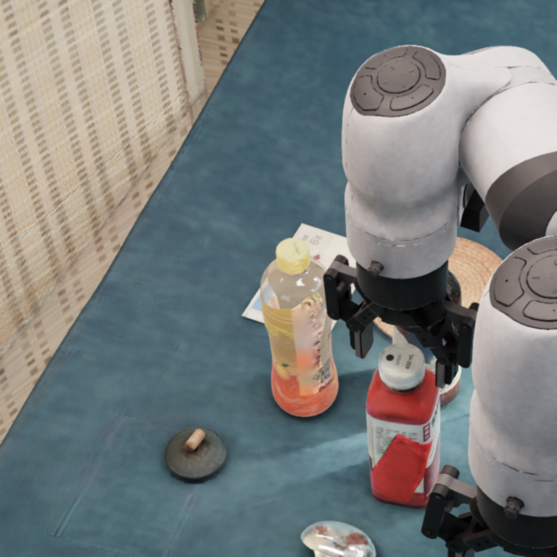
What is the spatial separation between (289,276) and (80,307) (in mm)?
617

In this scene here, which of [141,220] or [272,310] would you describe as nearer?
[272,310]

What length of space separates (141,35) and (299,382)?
500 mm

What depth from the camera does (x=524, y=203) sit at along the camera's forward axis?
1218 millimetres

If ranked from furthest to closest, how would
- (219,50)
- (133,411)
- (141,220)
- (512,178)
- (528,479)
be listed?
(219,50) > (141,220) > (133,411) > (512,178) > (528,479)

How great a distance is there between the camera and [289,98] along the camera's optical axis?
198.2 cm

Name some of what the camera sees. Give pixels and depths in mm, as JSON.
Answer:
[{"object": "round dark grey lid", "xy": [182, 460], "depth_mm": 1643}, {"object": "fruit drink bottle", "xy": [299, 360], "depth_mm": 1613}]

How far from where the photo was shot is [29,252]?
197.8cm

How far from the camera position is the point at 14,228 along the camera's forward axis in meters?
1.936

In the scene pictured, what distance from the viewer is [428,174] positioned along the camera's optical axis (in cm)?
125.9

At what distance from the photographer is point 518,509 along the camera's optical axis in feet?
3.394

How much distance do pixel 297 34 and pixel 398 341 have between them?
1.868 ft

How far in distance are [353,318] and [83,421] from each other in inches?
14.36

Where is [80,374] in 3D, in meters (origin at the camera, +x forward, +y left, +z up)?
(1.736, 0.201, -0.098)

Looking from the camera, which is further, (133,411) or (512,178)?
(133,411)

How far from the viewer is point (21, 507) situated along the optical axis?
1.635m

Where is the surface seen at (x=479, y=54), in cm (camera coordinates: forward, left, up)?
(128.6, -15.1, 16.8)

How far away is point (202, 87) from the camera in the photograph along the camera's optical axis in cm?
203.7
